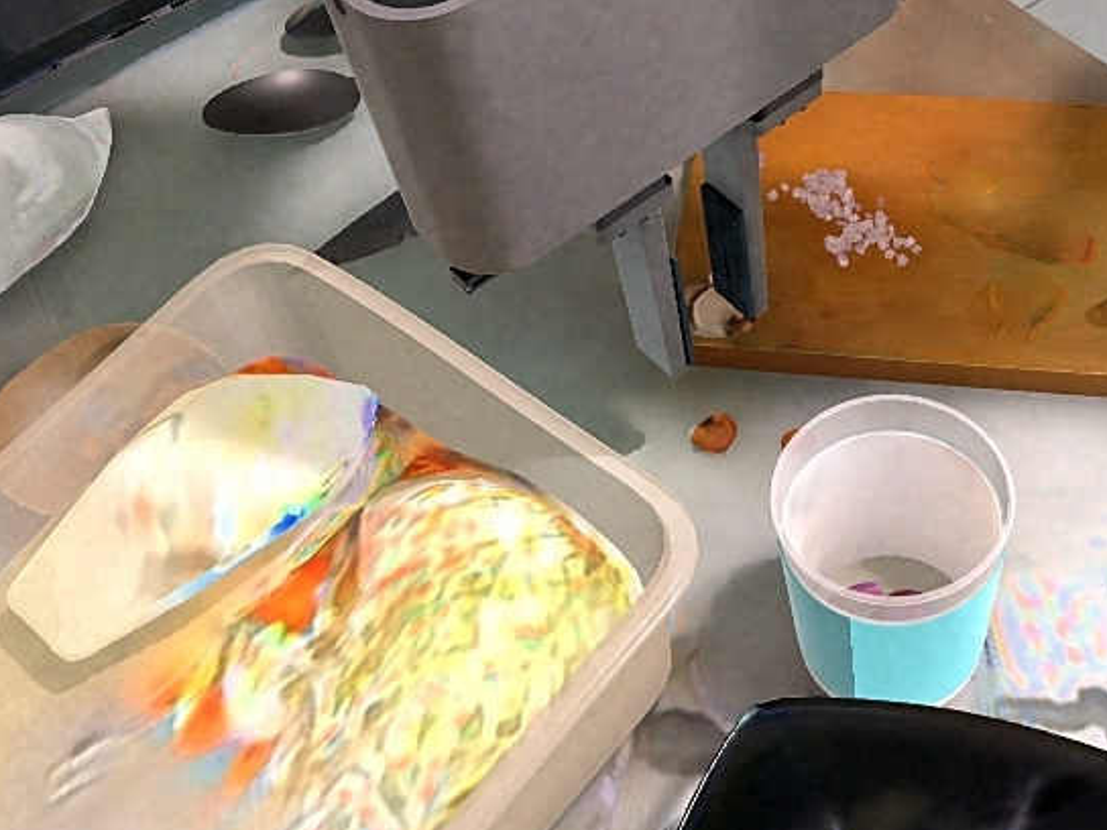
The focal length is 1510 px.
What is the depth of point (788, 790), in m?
0.408
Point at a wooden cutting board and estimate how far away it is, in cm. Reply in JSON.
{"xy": [1061, 316], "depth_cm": 53.6}
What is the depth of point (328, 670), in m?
0.418
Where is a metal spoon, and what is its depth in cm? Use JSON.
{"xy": [312, 92], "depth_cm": 65.0}
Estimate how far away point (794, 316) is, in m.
0.544
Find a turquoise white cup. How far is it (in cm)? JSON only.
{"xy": [847, 479], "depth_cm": 45.7}
